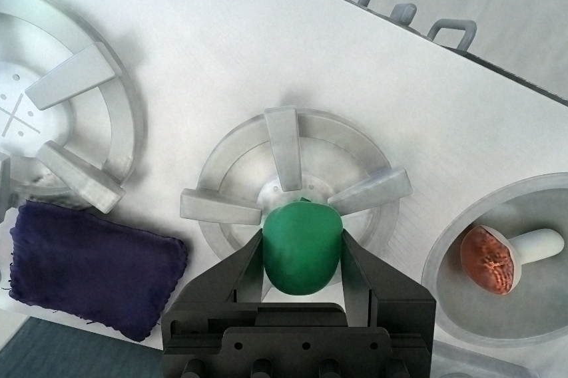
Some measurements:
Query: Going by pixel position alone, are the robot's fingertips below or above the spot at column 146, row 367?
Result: Above
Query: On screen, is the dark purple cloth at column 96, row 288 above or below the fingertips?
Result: Below
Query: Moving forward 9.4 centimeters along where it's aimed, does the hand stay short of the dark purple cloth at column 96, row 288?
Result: No
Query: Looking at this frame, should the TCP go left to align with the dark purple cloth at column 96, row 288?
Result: Yes
